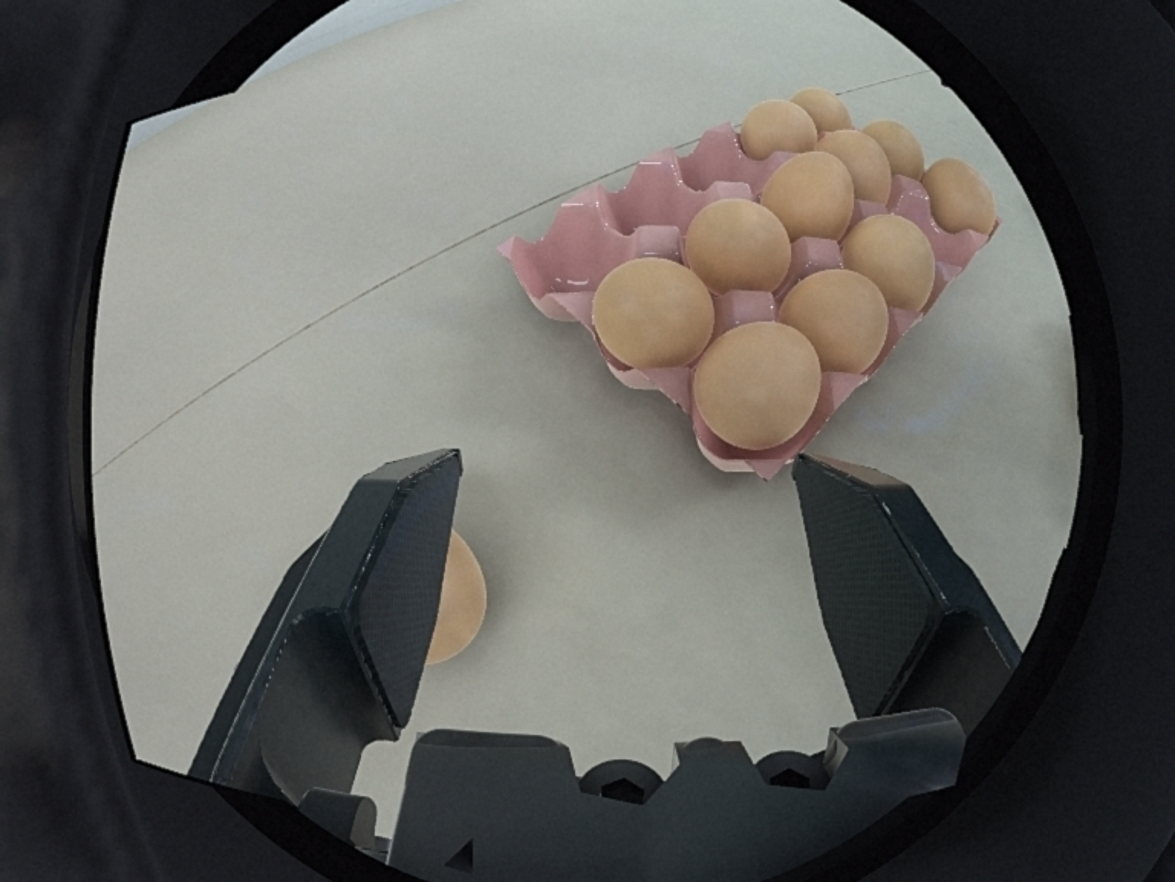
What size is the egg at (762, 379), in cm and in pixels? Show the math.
Actual size ~ 4.4 cm
Edges: (712, 430), (805, 337)
Size in pixels = sqrt((805 - 712)**2 + (430 - 337)**2) = 132 px
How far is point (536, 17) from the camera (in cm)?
46.0
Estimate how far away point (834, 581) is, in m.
0.088
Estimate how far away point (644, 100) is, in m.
0.363
